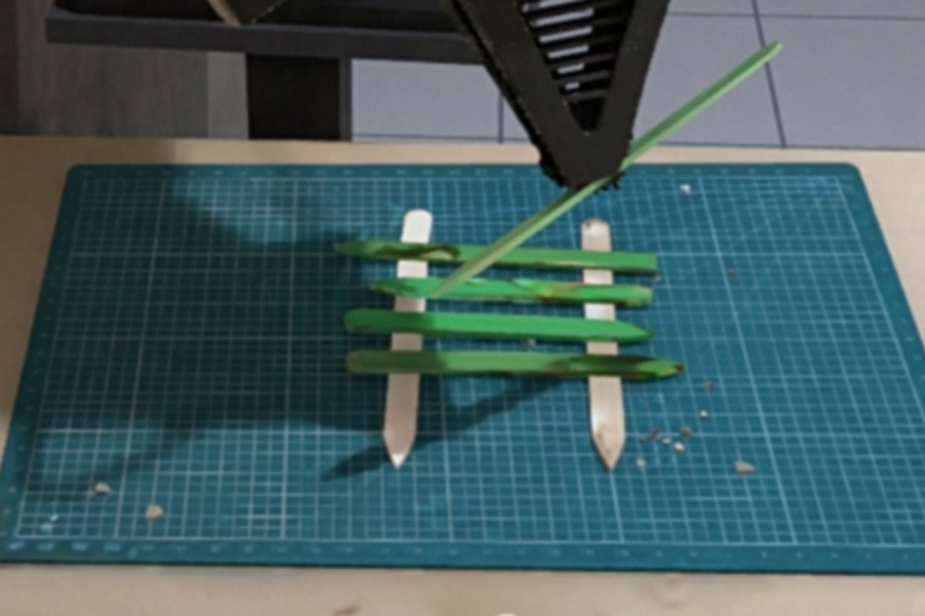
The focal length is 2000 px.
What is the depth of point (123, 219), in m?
0.735
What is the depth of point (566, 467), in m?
0.612
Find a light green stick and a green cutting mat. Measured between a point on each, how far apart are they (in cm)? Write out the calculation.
Light green stick: at (491, 254), depth ≈ 55.5 cm
Green cutting mat: at (831, 401), depth ≈ 63.2 cm
Offset across the image ≈ 12.6 cm
Depth offset = 63.2 - 55.5 = 7.7 cm
Straight-line distance = √(offset across the image² + depth offset²) = √(12.6² + 7.7²) = 14.8 cm
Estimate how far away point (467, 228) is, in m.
0.720
